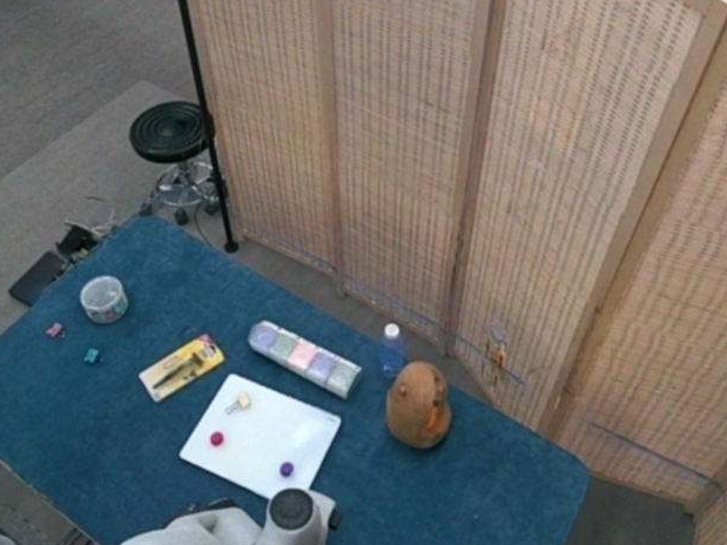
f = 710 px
true width of the whiteboard at [287, 439]:
30 cm.
the brown plush toy_width:
14 cm.
estimated 3D distance, the brown plush toy at [419, 388] to the stool at [165, 122]:
181 cm.
